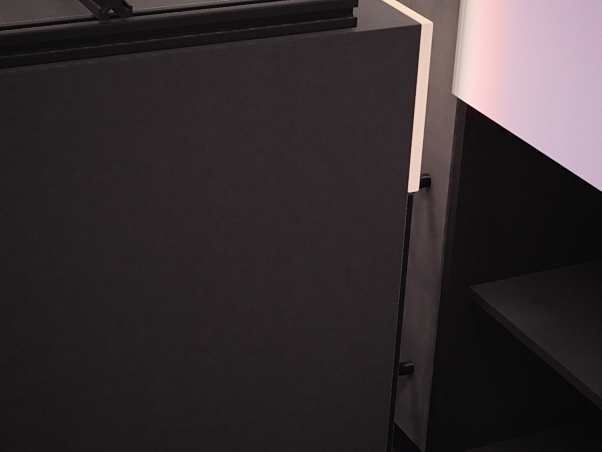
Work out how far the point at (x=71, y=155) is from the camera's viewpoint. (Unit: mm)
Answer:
838 mm.
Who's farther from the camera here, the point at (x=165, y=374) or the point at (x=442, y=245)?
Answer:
The point at (x=442, y=245).
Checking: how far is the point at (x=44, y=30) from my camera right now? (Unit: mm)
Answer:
800 mm.
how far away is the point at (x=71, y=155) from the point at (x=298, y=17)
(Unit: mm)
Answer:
160 mm.
